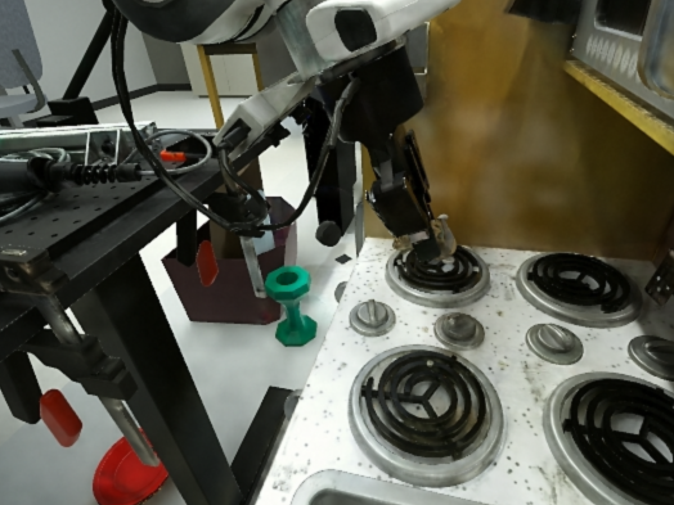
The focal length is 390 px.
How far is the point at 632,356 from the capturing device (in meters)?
0.367

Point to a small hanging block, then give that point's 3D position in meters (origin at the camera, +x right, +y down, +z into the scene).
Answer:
(655, 294), at (0.310, 0.041, 0.364)

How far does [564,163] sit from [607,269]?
141 mm

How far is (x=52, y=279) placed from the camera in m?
0.262

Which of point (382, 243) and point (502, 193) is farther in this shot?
point (382, 243)

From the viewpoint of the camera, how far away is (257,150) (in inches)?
22.89

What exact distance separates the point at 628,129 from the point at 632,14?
7.44 inches

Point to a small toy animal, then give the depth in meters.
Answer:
(441,237), 0.351 meters

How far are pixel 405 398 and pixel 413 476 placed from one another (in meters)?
0.064

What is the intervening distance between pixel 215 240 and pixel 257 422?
551mm

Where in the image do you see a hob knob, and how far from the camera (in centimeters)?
(652,347), 35.6 centimeters

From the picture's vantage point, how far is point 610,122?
0.421m

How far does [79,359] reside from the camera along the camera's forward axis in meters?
0.300

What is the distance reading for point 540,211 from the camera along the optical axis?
1.633ft

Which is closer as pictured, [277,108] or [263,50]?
[277,108]

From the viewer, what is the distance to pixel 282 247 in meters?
1.174

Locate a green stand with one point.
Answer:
[291, 332]

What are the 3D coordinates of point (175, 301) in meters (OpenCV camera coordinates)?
(-0.581, 0.177, 1.417)

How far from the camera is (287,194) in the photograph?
6.979ft

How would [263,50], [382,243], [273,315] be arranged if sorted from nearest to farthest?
[382,243]
[263,50]
[273,315]

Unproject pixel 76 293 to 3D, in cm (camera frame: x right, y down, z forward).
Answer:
(-20.7, 3.3, 31.5)
